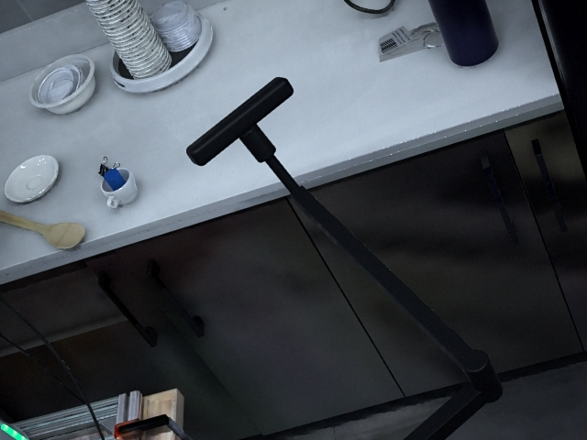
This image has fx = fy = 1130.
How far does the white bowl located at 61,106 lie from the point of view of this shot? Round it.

I'd estimate 2.3 m.

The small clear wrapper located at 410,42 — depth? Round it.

That's 2.1 m.

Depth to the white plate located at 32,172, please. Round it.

It's 2.3 m away.

